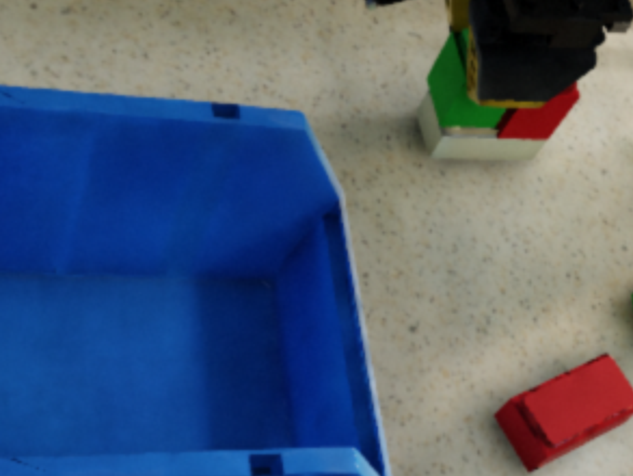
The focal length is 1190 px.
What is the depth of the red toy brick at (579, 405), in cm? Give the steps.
Actual size ≈ 6.6 cm
Endpoints: (508, 441), (628, 381)
Size in pixels = √((628 - 508)² + (441 - 381)²) = 134 px
Depth = focal length · actual size / size in pixels = 1190 · 6.6 / 134 = 58.6 cm
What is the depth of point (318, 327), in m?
0.504
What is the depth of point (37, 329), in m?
0.497
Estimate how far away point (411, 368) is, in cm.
55.8
